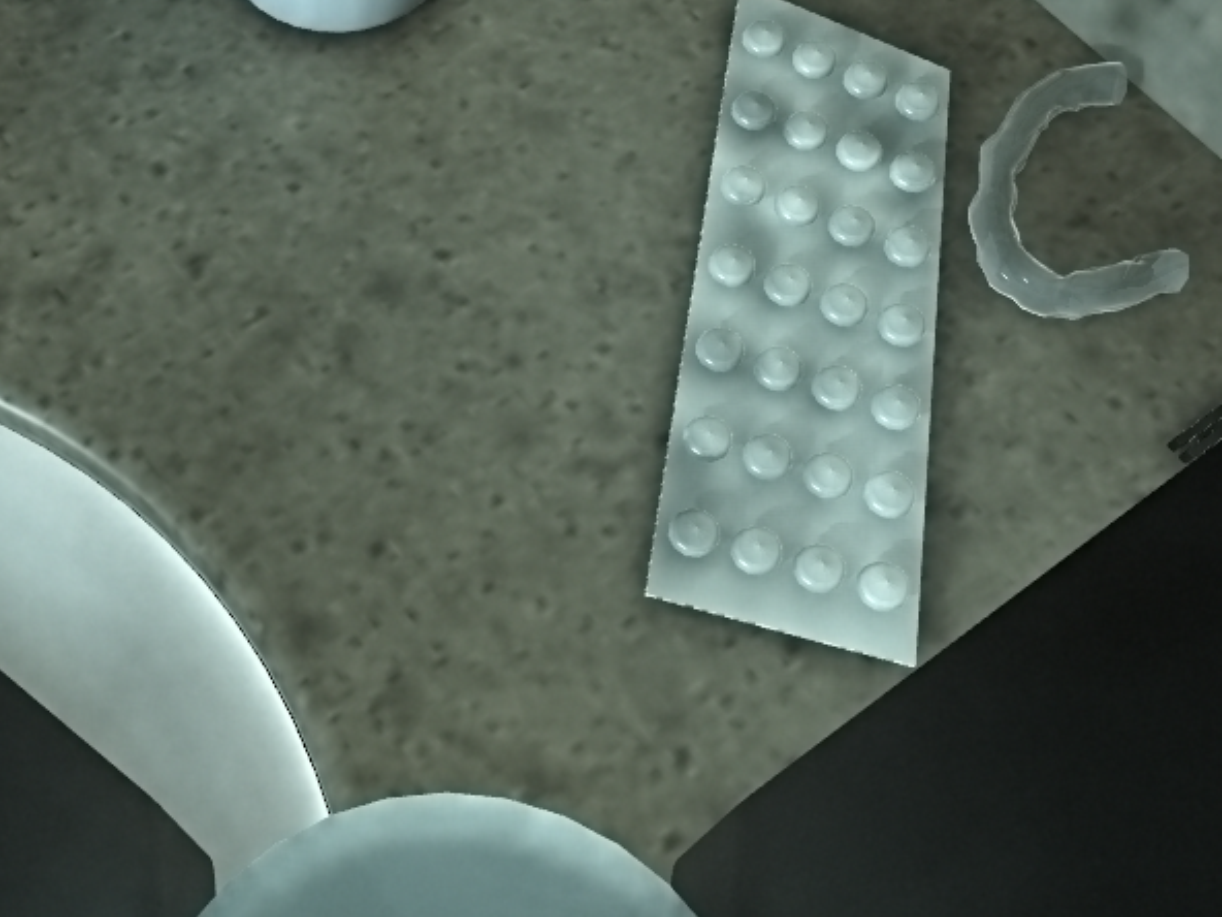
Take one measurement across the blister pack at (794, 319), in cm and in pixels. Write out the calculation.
Physical size ≈ 5.0 cm
Edge pixels: (689, 303), (935, 342)
Size in pixels = √((935 − 689)² + (342 − 303)²) = 249 px
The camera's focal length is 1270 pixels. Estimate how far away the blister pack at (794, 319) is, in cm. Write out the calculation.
Depth = focal length × physical size / size in pixels = 1270 × 5.0 / 249 = 25.5 cm
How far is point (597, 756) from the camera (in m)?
0.233
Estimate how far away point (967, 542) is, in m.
0.248
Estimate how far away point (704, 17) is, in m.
0.296
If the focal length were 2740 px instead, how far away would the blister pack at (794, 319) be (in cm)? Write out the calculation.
Depth = focal length × physical size / size in pixels = 2740 × 5.0 / 249 = 55.0 cm
